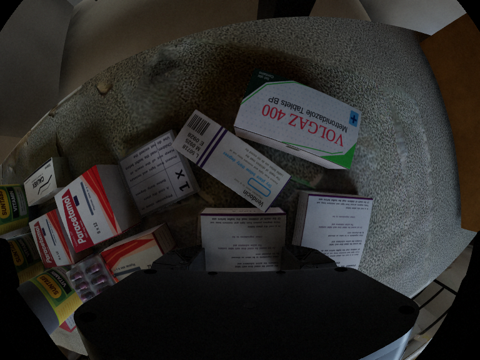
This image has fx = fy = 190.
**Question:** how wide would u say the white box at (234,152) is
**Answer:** About 3.7 centimeters, judging by the image.

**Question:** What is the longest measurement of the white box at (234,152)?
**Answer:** around 9.6 centimeters

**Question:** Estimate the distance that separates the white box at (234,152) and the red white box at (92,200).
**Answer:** Looks like 14.9 centimeters.

